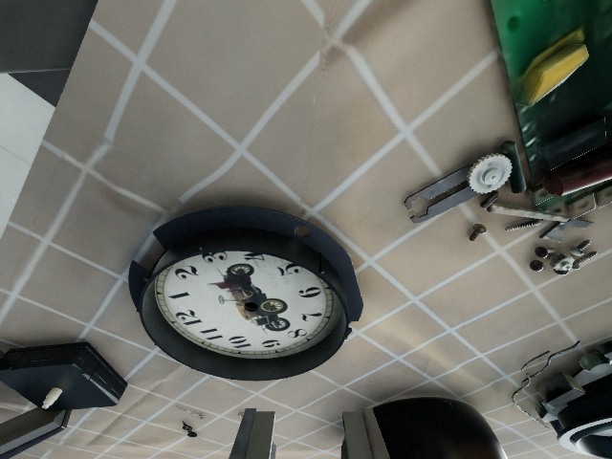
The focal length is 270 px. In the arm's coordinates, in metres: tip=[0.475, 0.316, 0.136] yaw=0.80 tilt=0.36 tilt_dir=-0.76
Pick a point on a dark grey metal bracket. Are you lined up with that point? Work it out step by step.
Dark grey metal bracket: at (432, 191)
Going straight down, the gripper lands at: (307, 319)
Error right in the picture ≈ 0.053 m
Error up in the picture ≈ 0.077 m
Picture right, in the arm's axes = (cos(yaw), sin(yaw)) = (cos(0.80), sin(0.80)) = (0.697, 0.717)
Picture up, in the arm's axes = (-sin(yaw), cos(yaw)) = (-0.717, 0.697)
Move = error right × picture right + error up × picture up = 0.053 × (0.697, 0.717) + 0.077 × (-0.717, 0.697) = (-0.018, 0.092) m
New position = tip + move = (0.475, 0.316) + (-0.018, 0.092) = (0.457, 0.408) m
Distance to move = √((-0.018)² + 0.092²) = 0.094 m
Lined up (within 0.02 m)? 0.094 ≥ 0.02, so no
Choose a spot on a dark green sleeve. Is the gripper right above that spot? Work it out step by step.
Dark green sleeve: at (514, 185)
Going straight down, the gripper lands at: (307, 319)
Error right in the picture ≈ 0.085 m
Error up in the picture ≈ 0.081 m
Picture right, in the arm's axes = (cos(yaw), sin(yaw)) = (cos(0.80), sin(0.80)) = (0.697, 0.717)
Picture up, in the arm's axes = (-sin(yaw), cos(yaw)) = (-0.717, 0.697)
Move = error right × picture right + error up × picture up = 0.085 × (0.697, 0.717) + 0.081 × (-0.717, 0.697) = (0.001, 0.117) m
New position = tip + move = (0.475, 0.316) + (0.001, 0.117) = (0.476, 0.433) m
Distance to move = √(0.001² + 0.117²) = 0.117 m
Lined up (within 0.02 m)? 0.117 ≥ 0.02, so no
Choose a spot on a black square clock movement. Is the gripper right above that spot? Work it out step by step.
Black square clock movement: at (84, 387)
Going straight down, the gripper lands at: (307, 319)
Error right in the picture ≈ -0.147 m
Error up in the picture ≈ -0.058 m
Picture right, in the arm's axes = (cos(yaw), sin(yaw)) = (cos(0.80), sin(0.80)) = (0.697, 0.717)
Picture up, in the arm's axes = (-sin(yaw), cos(yaw)) = (-0.717, 0.697)
Move = error right × picture right + error up × picture up = -0.147 × (0.697, 0.717) + (-0.058) × (-0.717, 0.697) = (-0.061, -0.146) m
New position = tip + move = (0.475, 0.316) + (-0.061, -0.146) = (0.414, 0.170) m
Distance to move = √((-0.061)² + (-0.146)²) = 0.158 m
Lined up (within 0.02 m)? 0.158 ≥ 0.02, so no
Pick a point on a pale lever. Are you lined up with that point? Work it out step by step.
Pale lever: at (488, 203)
Going straight down, the gripper lands at: (307, 319)
Error right in the picture ≈ 0.079 m
Error up in the picture ≈ 0.072 m
Picture right, in the arm's axes = (cos(yaw), sin(yaw)) = (cos(0.80), sin(0.80)) = (0.697, 0.717)
Picture up, in the arm's axes = (-sin(yaw), cos(yaw)) = (-0.717, 0.697)
Move = error right × picture right + error up × picture up = 0.079 × (0.697, 0.717) + 0.072 × (-0.717, 0.697) = (0.003, 0.107) m
New position = tip + move = (0.475, 0.316) + (0.003, 0.107) = (0.478, 0.423) m
Distance to move = √(0.003² + 0.107²) = 0.107 m
Lined up (within 0.02 m)? 0.107 ≥ 0.02, so no
